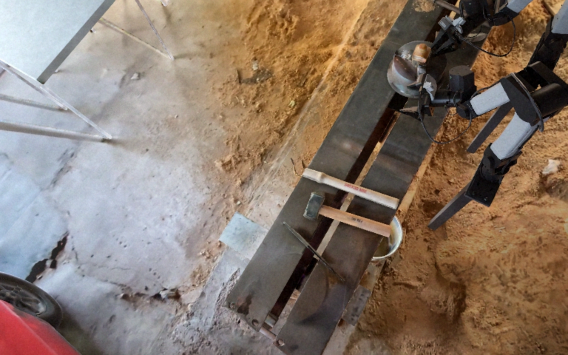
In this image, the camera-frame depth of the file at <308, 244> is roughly 1145 millimeters.
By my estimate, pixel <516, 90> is 793 millimeters from the camera.
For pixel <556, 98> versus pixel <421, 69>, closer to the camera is pixel <556, 98>.
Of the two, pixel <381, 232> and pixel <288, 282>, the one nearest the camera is pixel <381, 232>.
